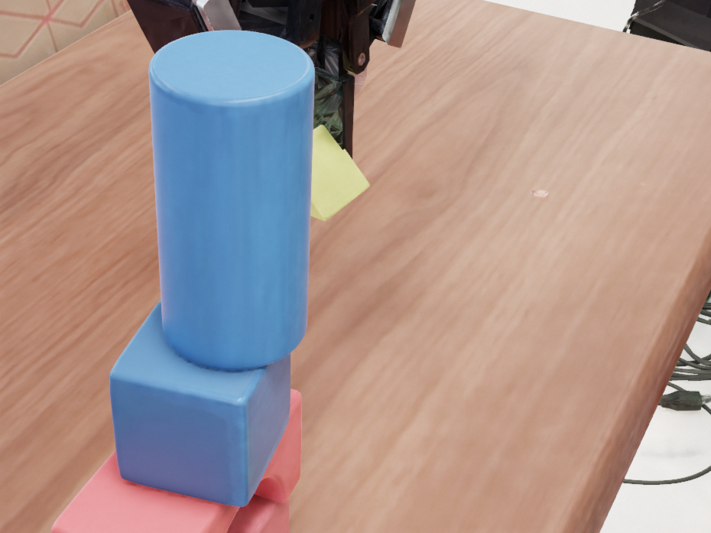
the blue cylinder block at pixel (225, 199) tip-to-tip length - 7 cm
Euclidean distance the blue cylinder block at pixel (225, 199) to the blue block at pixel (165, 417) - 5 cm
the blue block at pixel (165, 417) depth estimate - 24 cm
breadth of the blue cylinder block at pixel (225, 199) - 3 cm
depth of the blue cylinder block at pixel (225, 199) - 22 cm
